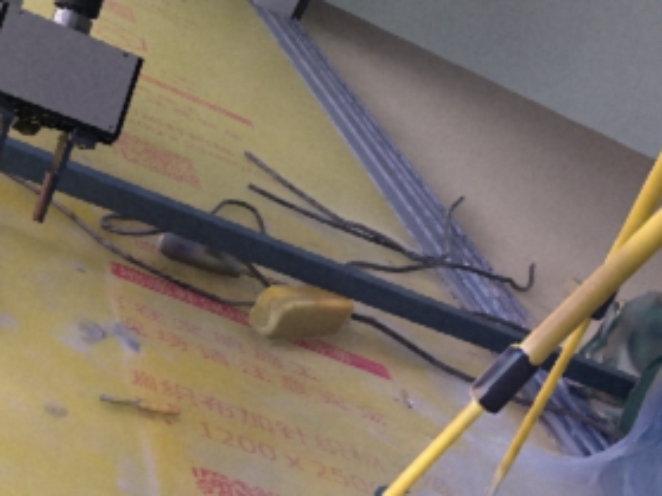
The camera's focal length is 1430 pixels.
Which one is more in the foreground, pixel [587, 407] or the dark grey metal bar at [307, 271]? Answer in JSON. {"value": "dark grey metal bar at [307, 271]"}
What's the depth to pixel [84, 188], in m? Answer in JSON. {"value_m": 1.53}
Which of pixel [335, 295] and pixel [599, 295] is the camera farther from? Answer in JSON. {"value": "pixel [335, 295]"}
